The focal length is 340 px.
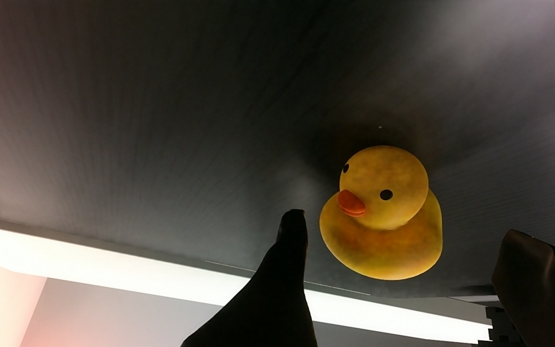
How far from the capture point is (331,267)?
326mm

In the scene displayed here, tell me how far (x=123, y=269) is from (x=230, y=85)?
0.482m

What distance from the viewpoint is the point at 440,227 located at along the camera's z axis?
12.8cm

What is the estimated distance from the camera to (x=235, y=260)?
358mm

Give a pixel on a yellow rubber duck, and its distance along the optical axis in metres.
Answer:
(385, 236), 0.113 metres

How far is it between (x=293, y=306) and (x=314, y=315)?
3.096 feet

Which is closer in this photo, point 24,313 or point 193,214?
point 193,214

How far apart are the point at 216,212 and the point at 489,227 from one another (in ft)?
0.500

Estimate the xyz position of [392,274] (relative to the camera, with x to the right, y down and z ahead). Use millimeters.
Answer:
(38, 33, 112)

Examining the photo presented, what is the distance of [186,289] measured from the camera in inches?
26.94

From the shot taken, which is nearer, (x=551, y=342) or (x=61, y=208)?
(x=551, y=342)

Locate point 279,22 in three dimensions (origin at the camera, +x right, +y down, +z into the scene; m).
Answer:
(0.001, -0.034, 0.077)

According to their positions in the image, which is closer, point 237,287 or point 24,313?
point 237,287

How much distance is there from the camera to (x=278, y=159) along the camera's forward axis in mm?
137

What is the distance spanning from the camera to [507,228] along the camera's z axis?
17.3 centimetres

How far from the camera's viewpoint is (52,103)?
12.1 centimetres

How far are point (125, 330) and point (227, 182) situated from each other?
4.932 ft

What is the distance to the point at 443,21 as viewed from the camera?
71 mm
